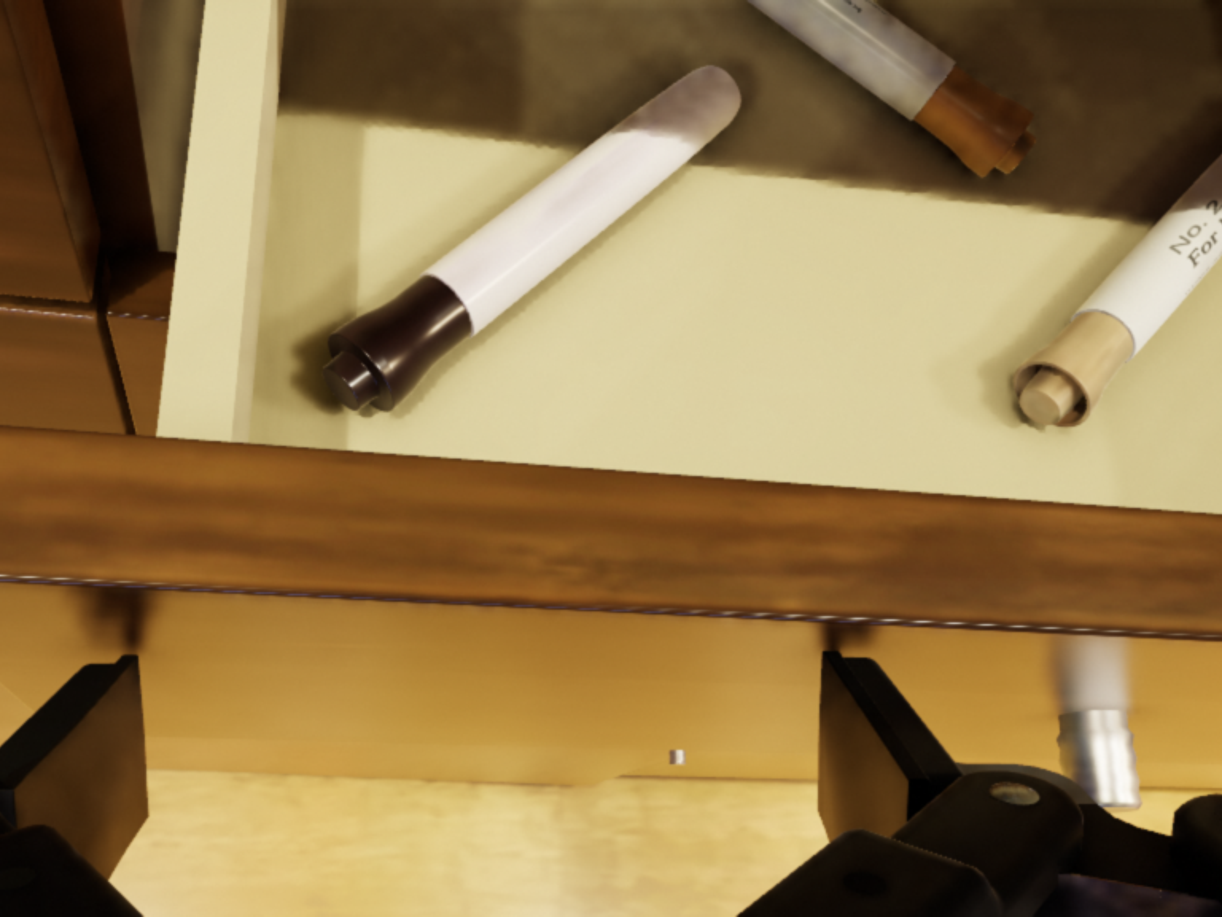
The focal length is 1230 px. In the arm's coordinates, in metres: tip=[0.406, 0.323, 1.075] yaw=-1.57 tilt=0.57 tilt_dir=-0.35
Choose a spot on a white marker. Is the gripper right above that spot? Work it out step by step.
White marker: pixel (1200, 245)
Spot straight below the gripper: (291, 869)
Gap right in the image ≈ 0.179 m
Gap up in the image ≈ 0.120 m
Image right, in the arm's axes = (cos(yaw), sin(yaw)) = (cos(-1.57), sin(-1.57)) = (0.001, -1.000)
Image up, in the arm's axes = (-sin(yaw), cos(yaw)) = (1.000, 0.001)
Move = gap right × image right + gap up × image up = 0.179 × (0.001, -1.000) + 0.120 × (1.000, 0.001) = (0.120, -0.179) m
Goal = tip + move = (0.406, 0.323) + (0.120, -0.179) = (0.526, 0.144) m
Distance to move = √(0.120² + (-0.179)²) = 0.216 m
Lined up (within 0.02 m)? 0.216 ≥ 0.02, so no
